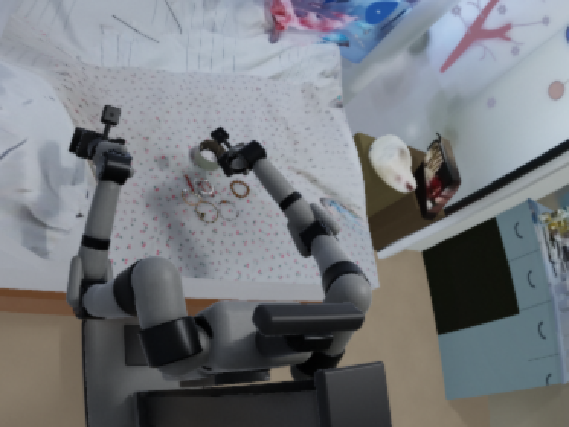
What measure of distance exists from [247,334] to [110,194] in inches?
16.01

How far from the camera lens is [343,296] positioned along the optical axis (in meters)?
0.672

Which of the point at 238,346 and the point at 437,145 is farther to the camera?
the point at 437,145

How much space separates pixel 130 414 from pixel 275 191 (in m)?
0.897

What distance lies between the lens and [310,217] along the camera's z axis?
3.171ft

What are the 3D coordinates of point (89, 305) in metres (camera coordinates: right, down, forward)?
(-0.383, 0.176, 0.688)

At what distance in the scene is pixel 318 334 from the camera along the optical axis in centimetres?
52.7

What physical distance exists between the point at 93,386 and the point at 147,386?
0.191 meters

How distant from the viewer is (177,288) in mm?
587

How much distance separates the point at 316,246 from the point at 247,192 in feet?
1.748

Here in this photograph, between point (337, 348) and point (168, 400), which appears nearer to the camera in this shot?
point (337, 348)

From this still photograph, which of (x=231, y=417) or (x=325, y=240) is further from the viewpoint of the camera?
(x=325, y=240)

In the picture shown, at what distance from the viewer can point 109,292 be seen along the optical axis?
62.6 centimetres

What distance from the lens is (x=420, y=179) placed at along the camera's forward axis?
6.255ft

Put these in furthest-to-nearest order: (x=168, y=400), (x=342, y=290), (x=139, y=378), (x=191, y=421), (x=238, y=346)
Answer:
(x=139, y=378) → (x=168, y=400) → (x=191, y=421) → (x=342, y=290) → (x=238, y=346)

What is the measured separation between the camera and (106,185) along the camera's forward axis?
745 millimetres

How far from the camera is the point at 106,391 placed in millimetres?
1127

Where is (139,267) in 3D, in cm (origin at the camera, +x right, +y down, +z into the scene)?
(-22.4, 8.2, 57.5)

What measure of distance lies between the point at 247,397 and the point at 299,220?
492 millimetres

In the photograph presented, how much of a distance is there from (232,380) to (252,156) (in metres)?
0.555

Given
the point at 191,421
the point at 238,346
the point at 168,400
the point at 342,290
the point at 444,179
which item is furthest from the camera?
the point at 444,179

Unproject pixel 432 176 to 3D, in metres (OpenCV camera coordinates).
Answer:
(0.728, -0.194, 1.842)

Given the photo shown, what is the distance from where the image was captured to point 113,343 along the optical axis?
3.979 ft
